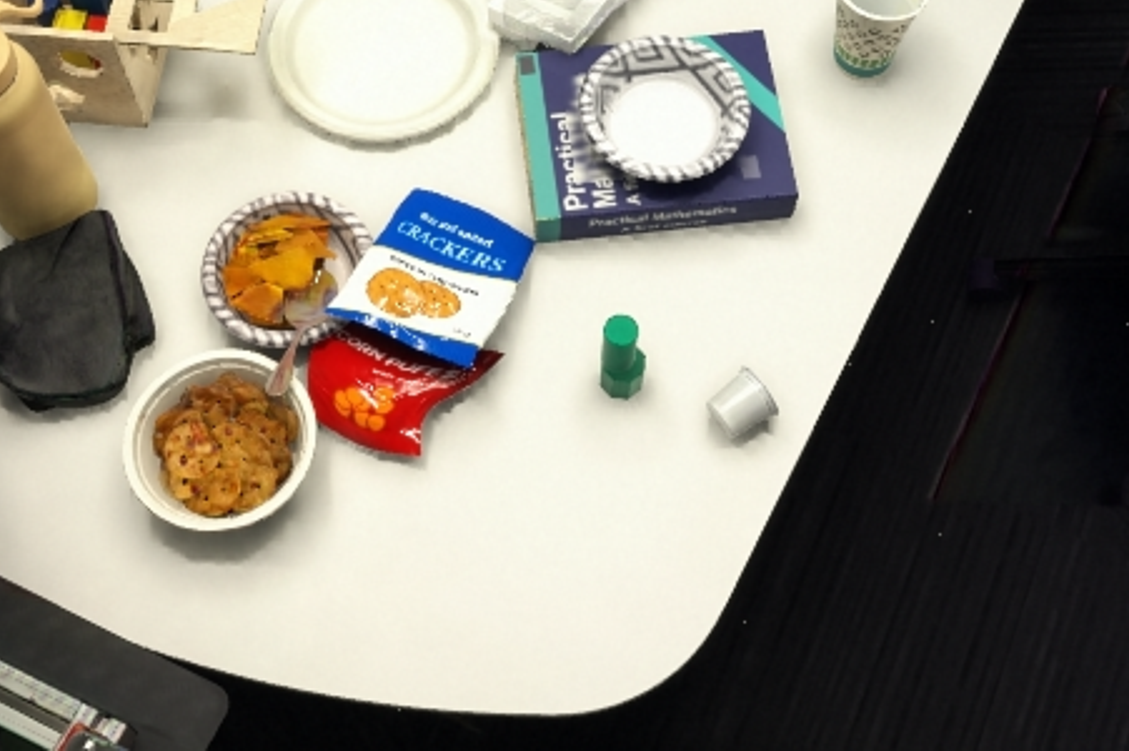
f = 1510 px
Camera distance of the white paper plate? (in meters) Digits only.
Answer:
1.47
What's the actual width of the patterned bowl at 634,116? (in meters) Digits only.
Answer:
0.15
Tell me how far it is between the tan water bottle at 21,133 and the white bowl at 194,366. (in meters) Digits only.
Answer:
0.23
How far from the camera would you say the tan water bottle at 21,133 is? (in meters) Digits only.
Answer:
1.22
